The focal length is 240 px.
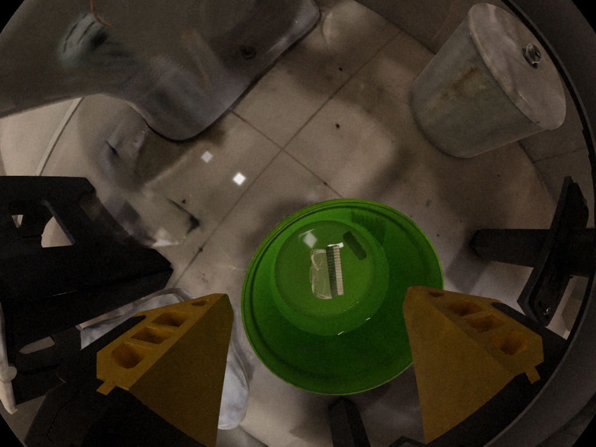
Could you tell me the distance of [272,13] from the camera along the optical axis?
0.34 metres

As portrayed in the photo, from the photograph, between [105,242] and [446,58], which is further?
[105,242]

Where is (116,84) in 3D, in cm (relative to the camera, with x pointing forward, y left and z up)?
(18.0, 19.5, 14.9)

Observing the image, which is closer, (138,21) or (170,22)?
(138,21)

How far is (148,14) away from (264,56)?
29.3cm

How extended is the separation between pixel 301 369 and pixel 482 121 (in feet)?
1.29

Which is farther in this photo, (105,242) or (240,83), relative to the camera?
(240,83)

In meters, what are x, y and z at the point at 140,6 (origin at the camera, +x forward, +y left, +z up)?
(0.103, 0.120, 0.165)

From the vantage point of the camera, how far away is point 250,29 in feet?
1.10

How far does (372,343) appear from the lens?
268 mm

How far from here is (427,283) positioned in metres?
0.22

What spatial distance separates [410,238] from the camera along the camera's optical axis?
225 mm

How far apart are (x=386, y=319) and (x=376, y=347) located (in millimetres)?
46

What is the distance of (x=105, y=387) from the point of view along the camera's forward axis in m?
0.03

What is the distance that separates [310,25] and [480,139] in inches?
15.40

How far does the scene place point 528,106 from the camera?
0.17m

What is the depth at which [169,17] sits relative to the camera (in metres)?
0.15
